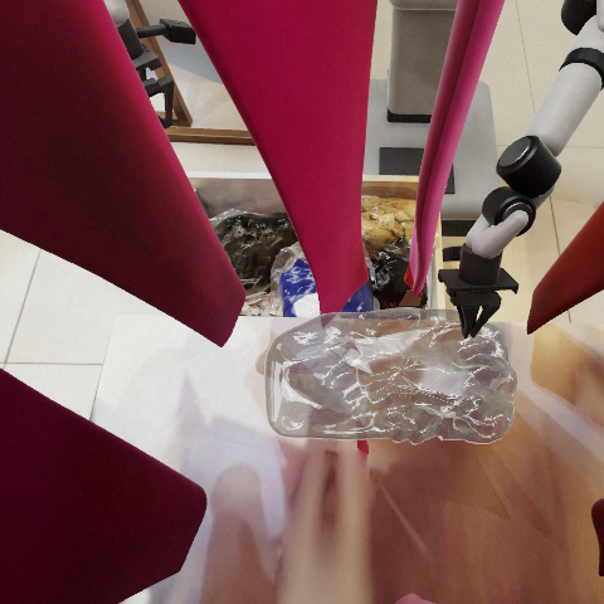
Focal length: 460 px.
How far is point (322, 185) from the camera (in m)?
0.43
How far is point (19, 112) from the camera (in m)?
0.26
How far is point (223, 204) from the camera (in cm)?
114.8
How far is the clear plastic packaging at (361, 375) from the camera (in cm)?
67.6
